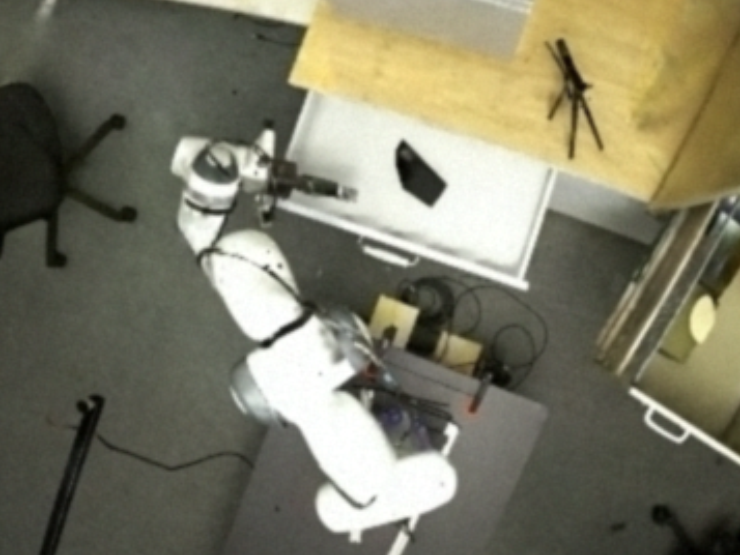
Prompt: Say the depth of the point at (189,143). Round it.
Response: About 1.1 m

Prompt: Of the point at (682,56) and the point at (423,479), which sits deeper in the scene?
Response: The point at (682,56)

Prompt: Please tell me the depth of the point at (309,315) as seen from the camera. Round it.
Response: About 0.9 m

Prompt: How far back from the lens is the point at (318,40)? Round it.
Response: About 1.3 m

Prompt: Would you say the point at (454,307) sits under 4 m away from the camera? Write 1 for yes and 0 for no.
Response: 1

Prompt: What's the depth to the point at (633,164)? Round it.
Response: About 1.2 m

